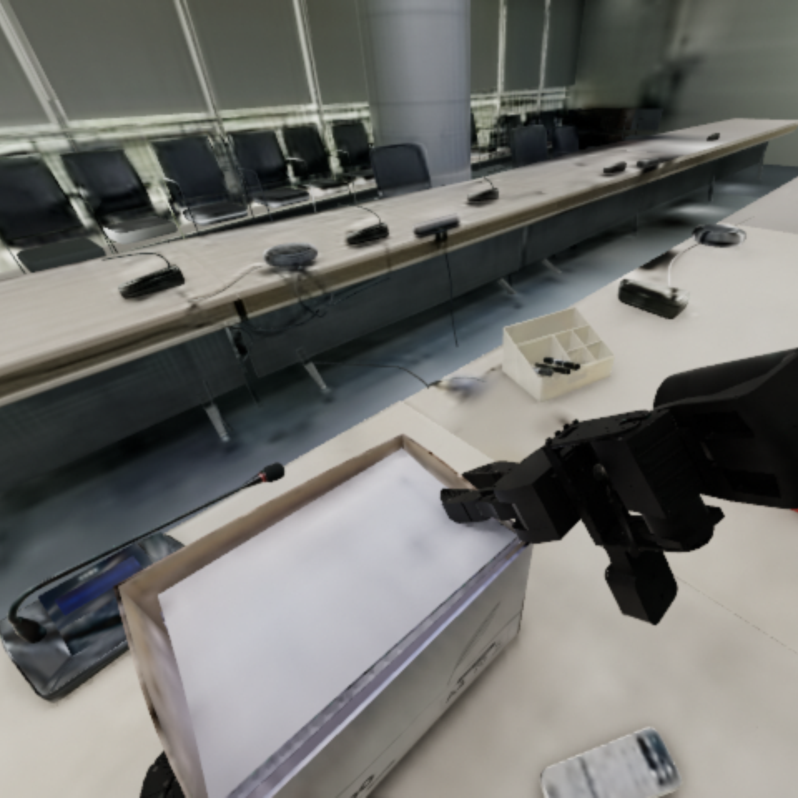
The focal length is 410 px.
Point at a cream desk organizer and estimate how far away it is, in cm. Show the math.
Pixel: (571, 343)
Edge pixels: (503, 372), (599, 336)
Span in pixels = sqrt((599 - 503)**2 + (372 - 336)**2) = 103 px
True span ~ 25.5 cm
Distance = focal length * true span / span in pixels = 410 * 25.5 / 103 = 101.5 cm
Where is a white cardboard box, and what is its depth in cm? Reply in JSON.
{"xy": [361, 765], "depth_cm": 37.2}
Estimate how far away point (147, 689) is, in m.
0.321
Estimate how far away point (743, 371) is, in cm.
27.9
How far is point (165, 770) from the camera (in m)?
0.403
